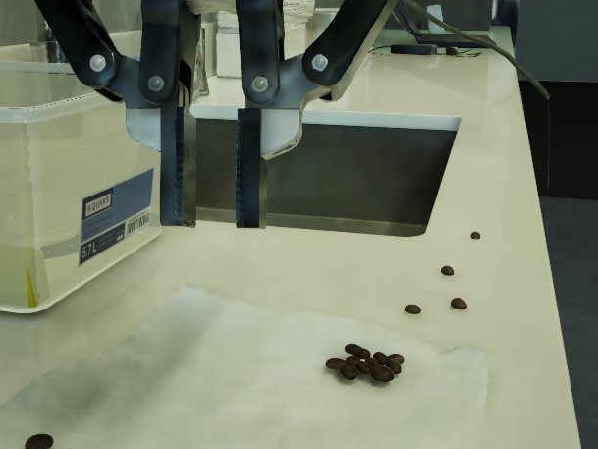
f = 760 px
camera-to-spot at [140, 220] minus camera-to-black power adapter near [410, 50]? -1.496 metres
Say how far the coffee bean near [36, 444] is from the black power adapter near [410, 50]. 1.835 metres
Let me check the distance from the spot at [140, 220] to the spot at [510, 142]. 0.518 metres
